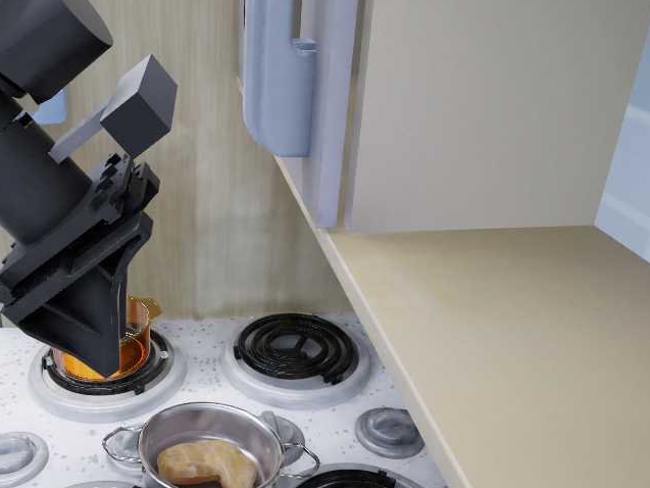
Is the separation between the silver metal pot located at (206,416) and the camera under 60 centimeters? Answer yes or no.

yes

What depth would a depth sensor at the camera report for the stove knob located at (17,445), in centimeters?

approx. 44.2 centimeters

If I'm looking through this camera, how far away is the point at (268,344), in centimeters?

approx. 58.1 centimeters

